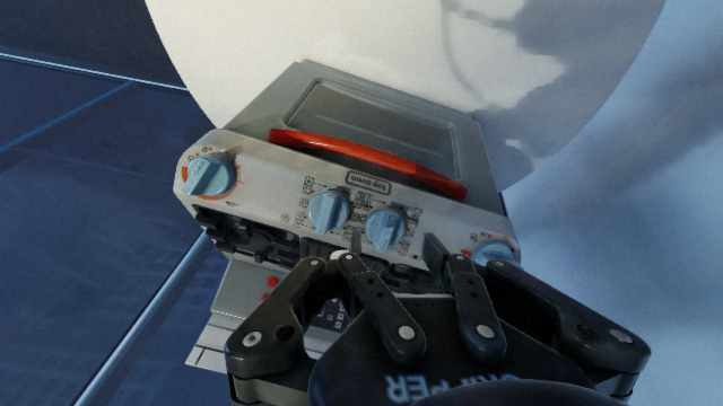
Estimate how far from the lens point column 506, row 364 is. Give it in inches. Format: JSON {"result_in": 2.5}
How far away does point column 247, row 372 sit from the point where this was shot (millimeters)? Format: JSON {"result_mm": 63}
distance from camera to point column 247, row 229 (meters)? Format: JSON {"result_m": 0.232}
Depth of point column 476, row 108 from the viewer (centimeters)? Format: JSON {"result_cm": 44.3}
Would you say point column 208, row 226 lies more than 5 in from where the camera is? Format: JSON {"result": true}
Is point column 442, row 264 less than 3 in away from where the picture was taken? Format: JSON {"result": false}
